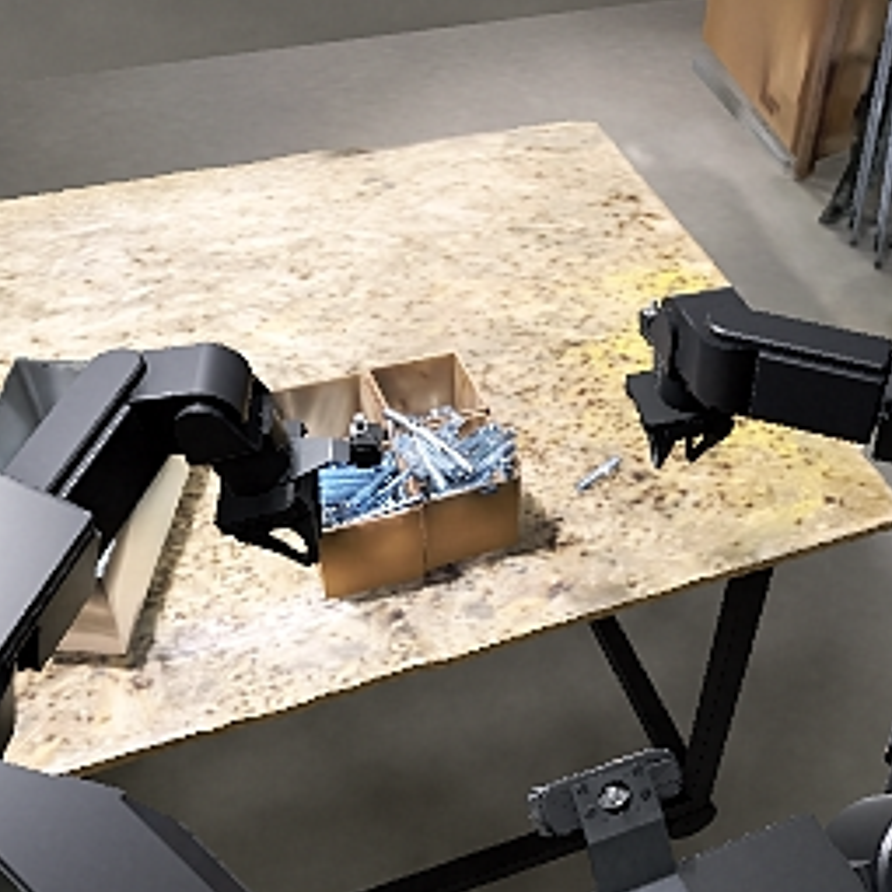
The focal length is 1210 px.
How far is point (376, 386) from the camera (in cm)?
138.8
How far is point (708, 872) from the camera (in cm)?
75.4
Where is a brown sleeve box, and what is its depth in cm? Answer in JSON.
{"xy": [470, 526], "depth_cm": 133.4}
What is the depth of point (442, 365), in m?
1.449
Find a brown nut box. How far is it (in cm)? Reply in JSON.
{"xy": [386, 383], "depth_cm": 143.3}
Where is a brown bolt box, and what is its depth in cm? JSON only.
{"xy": [393, 554], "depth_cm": 130.5}
